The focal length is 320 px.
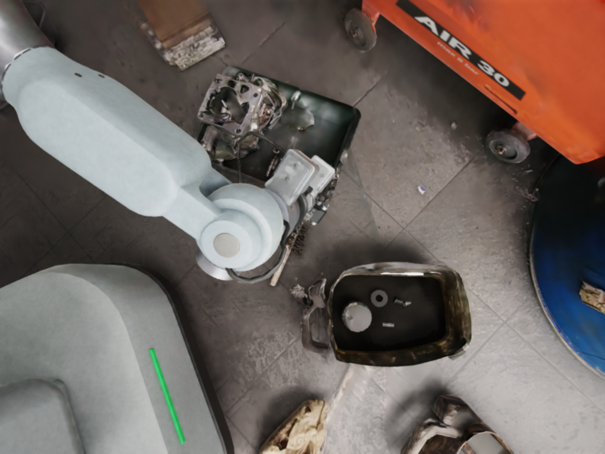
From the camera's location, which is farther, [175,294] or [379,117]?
[379,117]

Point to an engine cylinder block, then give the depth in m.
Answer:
[225, 98], 0.694 m

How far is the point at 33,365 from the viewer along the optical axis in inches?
19.76

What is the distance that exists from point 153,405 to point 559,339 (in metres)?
0.821

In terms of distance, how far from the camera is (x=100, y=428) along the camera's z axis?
19.04 inches

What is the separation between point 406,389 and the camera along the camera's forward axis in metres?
0.708

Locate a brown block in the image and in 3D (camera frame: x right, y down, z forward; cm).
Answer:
(185, 19), at (-27.1, -48.2, 74.3)

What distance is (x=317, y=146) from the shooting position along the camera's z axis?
0.795 meters

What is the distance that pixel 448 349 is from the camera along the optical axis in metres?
0.643

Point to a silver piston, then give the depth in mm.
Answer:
[358,315], 684 mm

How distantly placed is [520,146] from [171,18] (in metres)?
0.831

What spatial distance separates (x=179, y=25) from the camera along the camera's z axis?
2.435 ft

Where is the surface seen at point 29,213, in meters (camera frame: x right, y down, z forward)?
(-0.713, -0.036, 0.835)

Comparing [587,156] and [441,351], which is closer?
[587,156]

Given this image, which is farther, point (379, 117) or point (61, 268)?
point (379, 117)

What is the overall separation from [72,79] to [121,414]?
47.0 centimetres

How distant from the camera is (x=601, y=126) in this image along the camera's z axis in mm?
495

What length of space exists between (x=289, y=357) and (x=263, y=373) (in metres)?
0.072

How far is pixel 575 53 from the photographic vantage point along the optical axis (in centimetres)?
47.3

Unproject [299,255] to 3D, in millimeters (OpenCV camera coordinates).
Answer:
(-8, 66, 752)
